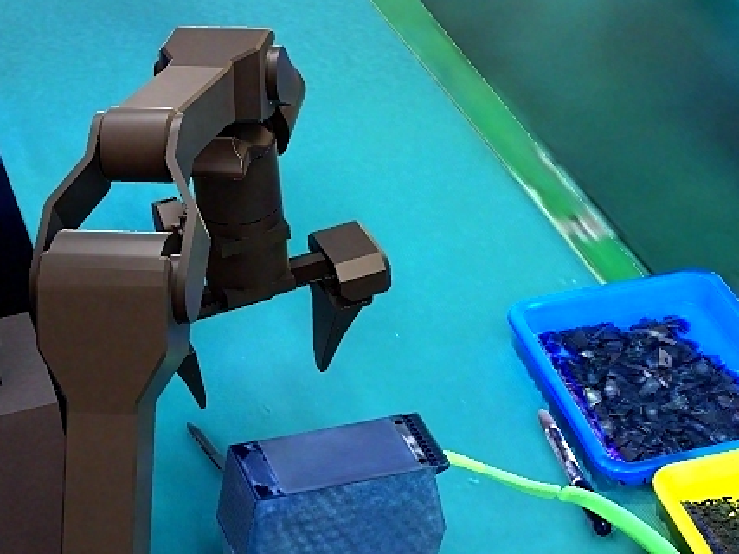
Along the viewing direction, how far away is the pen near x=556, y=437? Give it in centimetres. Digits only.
139

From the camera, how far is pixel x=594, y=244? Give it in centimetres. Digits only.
164

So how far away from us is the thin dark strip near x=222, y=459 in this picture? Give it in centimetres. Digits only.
140

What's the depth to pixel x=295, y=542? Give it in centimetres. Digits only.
120

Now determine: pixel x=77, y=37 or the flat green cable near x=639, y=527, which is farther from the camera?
pixel x=77, y=37

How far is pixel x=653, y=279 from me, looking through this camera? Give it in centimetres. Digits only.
153

